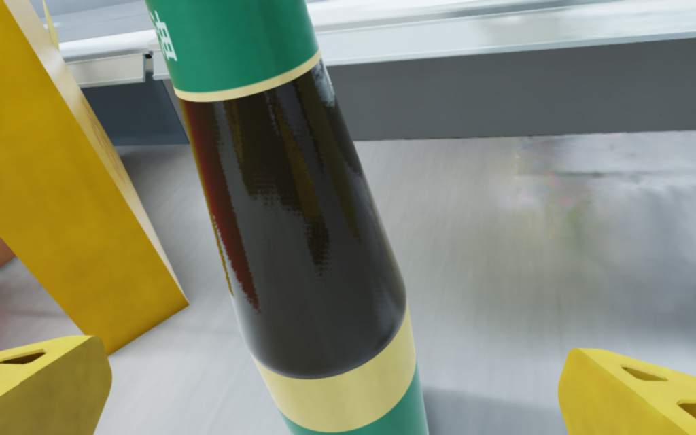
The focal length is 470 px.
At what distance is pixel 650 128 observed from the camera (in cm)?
41.4

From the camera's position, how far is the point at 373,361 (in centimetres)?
15.3

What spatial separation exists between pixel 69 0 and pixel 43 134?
859 mm

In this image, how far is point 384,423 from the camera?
17.3 cm

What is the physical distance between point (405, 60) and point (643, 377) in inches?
15.80

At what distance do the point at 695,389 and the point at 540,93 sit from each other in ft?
1.297

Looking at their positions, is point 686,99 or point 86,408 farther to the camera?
point 686,99

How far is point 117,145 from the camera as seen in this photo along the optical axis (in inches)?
24.70

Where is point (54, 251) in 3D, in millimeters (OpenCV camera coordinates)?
(-173, 20, 274)

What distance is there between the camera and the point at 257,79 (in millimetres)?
105

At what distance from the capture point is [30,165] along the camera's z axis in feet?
0.822

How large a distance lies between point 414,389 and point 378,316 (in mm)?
56

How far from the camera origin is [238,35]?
3.92 inches

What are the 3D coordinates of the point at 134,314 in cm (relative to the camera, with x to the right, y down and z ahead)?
(-14.7, 6.7, 32.1)

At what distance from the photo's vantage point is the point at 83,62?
559 millimetres

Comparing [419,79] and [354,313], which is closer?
[354,313]

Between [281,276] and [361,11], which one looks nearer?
[281,276]
